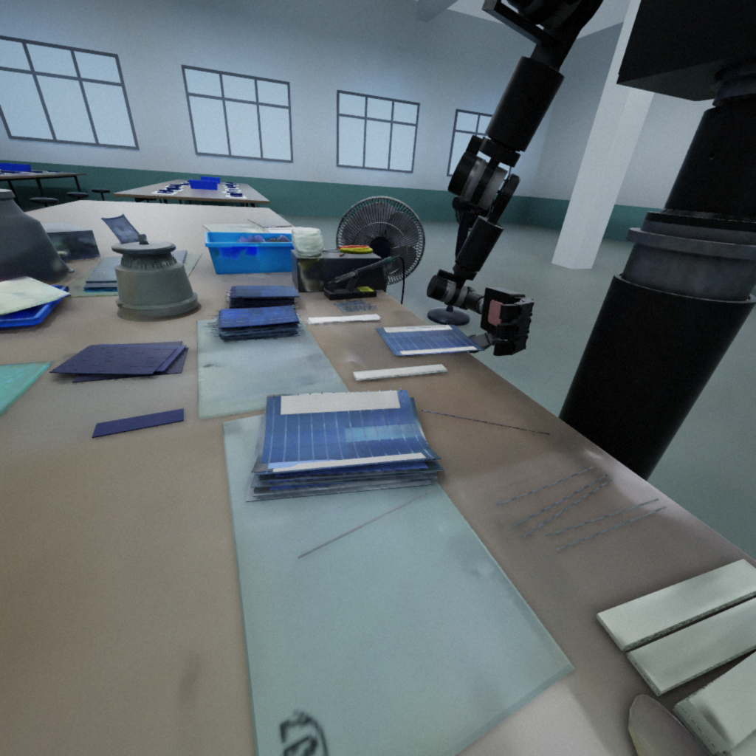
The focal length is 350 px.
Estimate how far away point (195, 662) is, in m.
0.254
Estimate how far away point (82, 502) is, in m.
0.366
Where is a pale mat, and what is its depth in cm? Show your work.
Position in the image: (409, 585)
Edges: (240, 597), (502, 570)
Size in pixels = sqrt((502 - 240)^2 + (597 - 570)^2) = 263 px
Real size ≈ 23.5 cm
Distance from the camera = focal length * real size / size in pixels = 350 * 23.5 / 263 = 31.3 cm
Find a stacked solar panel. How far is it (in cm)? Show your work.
Position in the image: (335, 424)
Edges: (265, 435), (416, 422)
Size in pixels = sqrt((416 - 265)^2 + (435 - 422)^2) = 152 px
Real size ≈ 20.9 cm
Distance from the camera = focal length * real size / size in pixels = 350 * 20.9 / 152 = 48.1 cm
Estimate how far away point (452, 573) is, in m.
0.323
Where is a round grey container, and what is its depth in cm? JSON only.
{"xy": [162, 281], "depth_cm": 78.5}
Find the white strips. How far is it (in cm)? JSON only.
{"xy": [714, 585], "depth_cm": 32.4}
